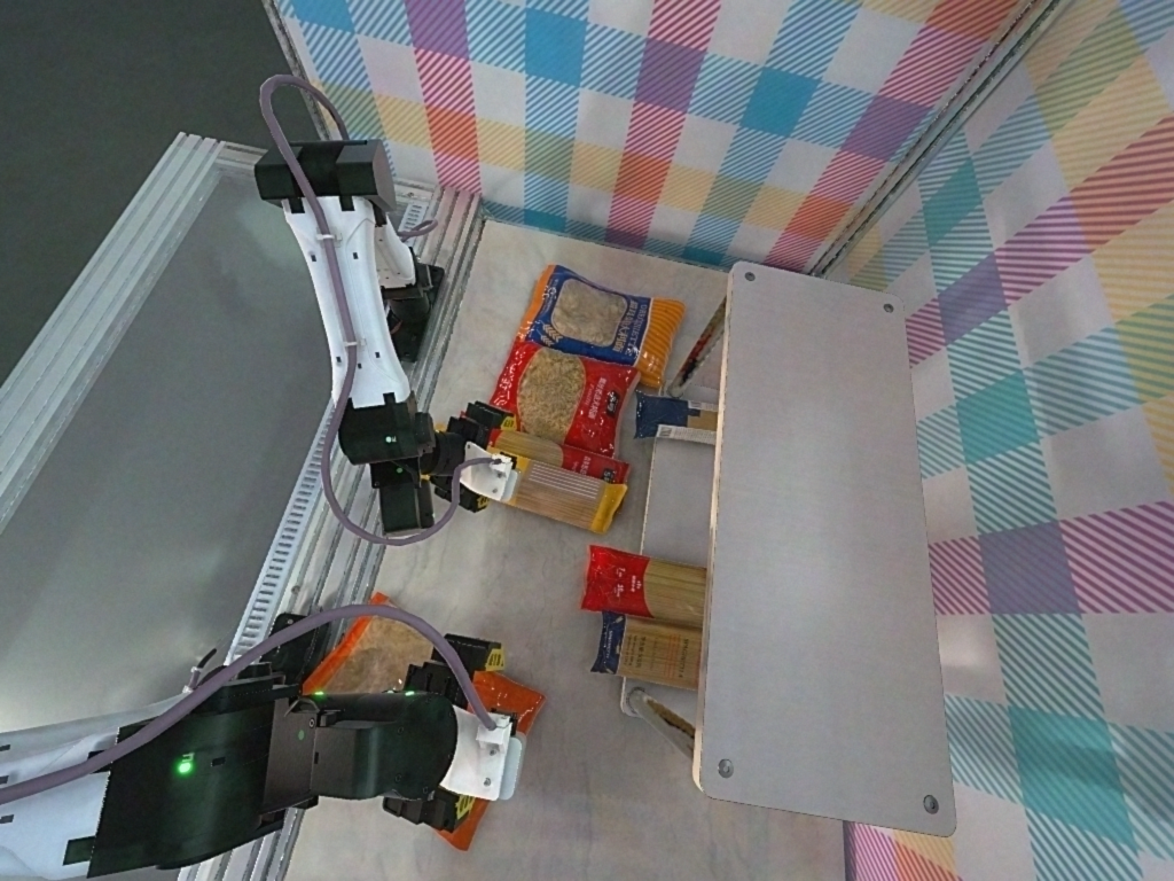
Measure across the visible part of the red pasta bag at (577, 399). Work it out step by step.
Physical span ≈ 22.4 cm
Opposite edges: (498, 378), (624, 412)
Span in the image = √((624 - 498)² + (412 - 378)²) = 131 px
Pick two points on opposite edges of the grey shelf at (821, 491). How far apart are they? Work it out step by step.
Physical span ≈ 49.9 cm
Opposite edges: (781, 809), (848, 284)
Span in the image = √((848 - 781)² + (809 - 284)²) = 529 px
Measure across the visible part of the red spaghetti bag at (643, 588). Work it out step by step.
Physical span ≈ 7.9 cm
Opposite edges: (640, 615), (648, 556)
Span in the image = √((648 - 640)² + (615 - 556)²) = 60 px
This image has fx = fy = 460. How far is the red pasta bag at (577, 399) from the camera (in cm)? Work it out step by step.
Distance from the camera = focal length × physical span / span in the image = 460 × 22.4 / 131 = 78.7 cm
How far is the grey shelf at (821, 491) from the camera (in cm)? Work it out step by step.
Distance from the camera = focal length × physical span / span in the image = 460 × 49.9 / 529 = 43.4 cm
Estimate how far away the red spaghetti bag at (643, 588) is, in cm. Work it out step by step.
Distance from the camera = focal length × physical span / span in the image = 460 × 7.9 / 60 = 60.6 cm
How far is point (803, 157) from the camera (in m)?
0.788
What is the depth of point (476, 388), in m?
0.800
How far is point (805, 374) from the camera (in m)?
0.472
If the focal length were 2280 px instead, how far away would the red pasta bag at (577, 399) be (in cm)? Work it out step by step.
Distance from the camera = focal length × physical span / span in the image = 2280 × 22.4 / 131 = 389.9 cm
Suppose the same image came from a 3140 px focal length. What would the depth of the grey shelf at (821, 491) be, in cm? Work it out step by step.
Distance from the camera = focal length × physical span / span in the image = 3140 × 49.9 / 529 = 296.2 cm
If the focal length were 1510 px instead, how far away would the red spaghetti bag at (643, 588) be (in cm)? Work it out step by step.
Distance from the camera = focal length × physical span / span in the image = 1510 × 7.9 / 60 = 198.8 cm
